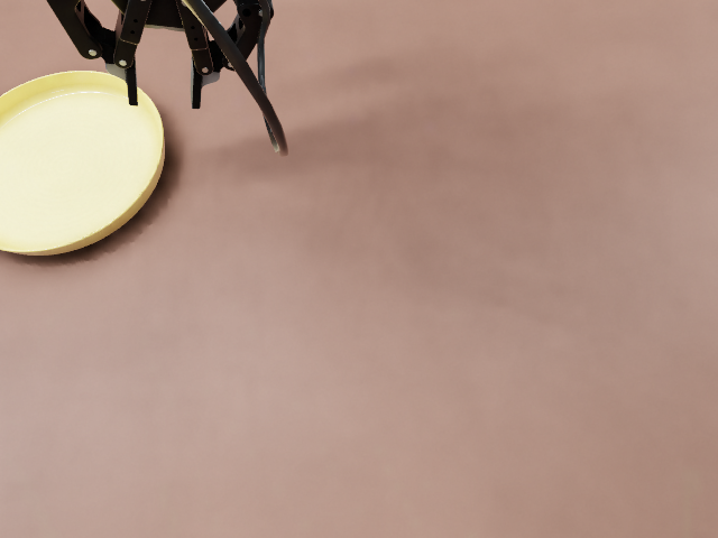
As seen in the photo, which lies farther from the camera: the surface at [378, 370] or the surface at [364, 111]?
The surface at [364, 111].

hey which is further back, the surface at [76, 345] or the surface at [599, 43]
The surface at [599, 43].

Out of the surface at [705, 247] and the surface at [48, 527], which is closer in?
The surface at [48, 527].

Less than 170 millimetres between the lens and the surface at [385, 402]? Reply YES or NO.
NO.

